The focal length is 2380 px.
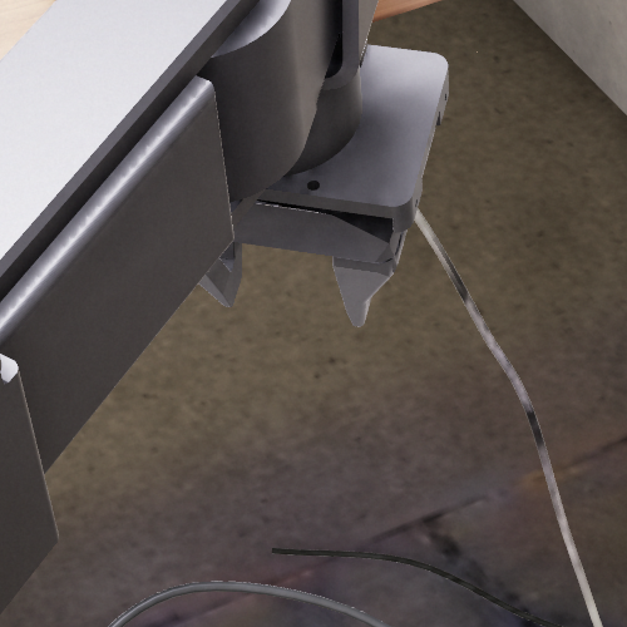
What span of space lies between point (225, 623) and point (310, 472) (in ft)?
0.633

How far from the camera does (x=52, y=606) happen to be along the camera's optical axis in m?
2.079

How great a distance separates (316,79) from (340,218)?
0.078 meters

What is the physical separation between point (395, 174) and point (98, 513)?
57.27 inches

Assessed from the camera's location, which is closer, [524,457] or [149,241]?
[149,241]

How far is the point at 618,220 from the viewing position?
2.433 m

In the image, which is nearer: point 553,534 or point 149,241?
point 149,241

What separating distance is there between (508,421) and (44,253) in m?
1.672

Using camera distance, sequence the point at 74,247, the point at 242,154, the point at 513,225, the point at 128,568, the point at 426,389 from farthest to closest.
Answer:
the point at 513,225, the point at 426,389, the point at 128,568, the point at 242,154, the point at 74,247

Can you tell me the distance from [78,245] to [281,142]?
0.097 meters

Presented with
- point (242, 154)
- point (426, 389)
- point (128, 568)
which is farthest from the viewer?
point (426, 389)

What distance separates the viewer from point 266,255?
2.410 metres

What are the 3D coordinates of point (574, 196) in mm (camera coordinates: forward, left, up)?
(2463, -270, 121)

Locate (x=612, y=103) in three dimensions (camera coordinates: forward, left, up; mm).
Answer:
(2574, -323, 227)

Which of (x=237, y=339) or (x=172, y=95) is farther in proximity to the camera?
(x=237, y=339)

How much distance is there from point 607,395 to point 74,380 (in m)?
1.681

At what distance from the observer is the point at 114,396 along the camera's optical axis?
226.7cm

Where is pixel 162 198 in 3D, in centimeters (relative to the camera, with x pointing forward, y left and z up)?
(60.8, 3.9, 2.9)

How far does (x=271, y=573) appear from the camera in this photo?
209.9cm

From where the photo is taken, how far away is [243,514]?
215.1 cm

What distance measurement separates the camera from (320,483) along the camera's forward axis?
2177mm

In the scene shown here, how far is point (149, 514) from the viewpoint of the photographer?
2155 millimetres

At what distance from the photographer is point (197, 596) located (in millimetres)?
2082
